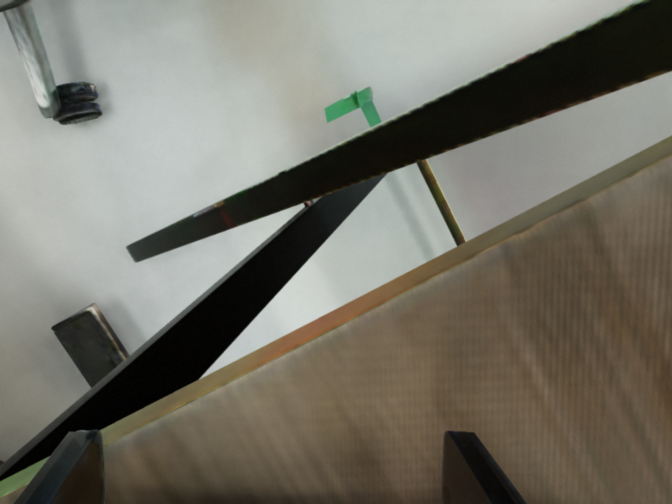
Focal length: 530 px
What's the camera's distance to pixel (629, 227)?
Approximately 0.144 metres.
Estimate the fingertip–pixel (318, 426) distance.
Approximately 0.015 metres.
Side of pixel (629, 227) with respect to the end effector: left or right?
Right.
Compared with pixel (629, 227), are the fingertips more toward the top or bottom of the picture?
Bottom.
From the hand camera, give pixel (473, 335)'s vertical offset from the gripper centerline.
Up by 0.029 metres.
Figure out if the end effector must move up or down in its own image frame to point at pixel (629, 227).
Up.
